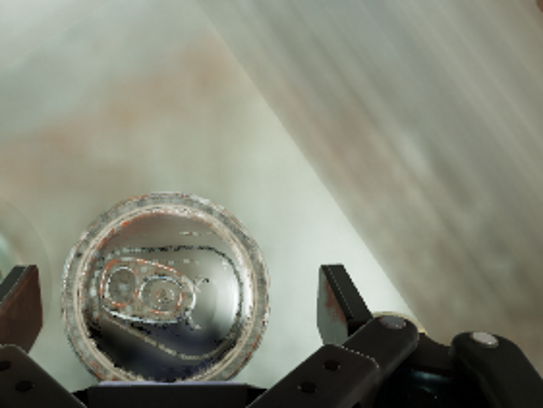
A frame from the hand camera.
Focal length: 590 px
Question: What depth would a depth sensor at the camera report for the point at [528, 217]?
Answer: Roughly 22.8 centimeters

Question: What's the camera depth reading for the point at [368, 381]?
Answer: Roughly 11.5 centimeters

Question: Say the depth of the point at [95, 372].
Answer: Roughly 14.3 centimeters

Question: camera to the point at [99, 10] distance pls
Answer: Roughly 26.0 centimeters

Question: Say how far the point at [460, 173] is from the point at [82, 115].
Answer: Roughly 16.0 centimeters

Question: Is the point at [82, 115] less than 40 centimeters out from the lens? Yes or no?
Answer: Yes

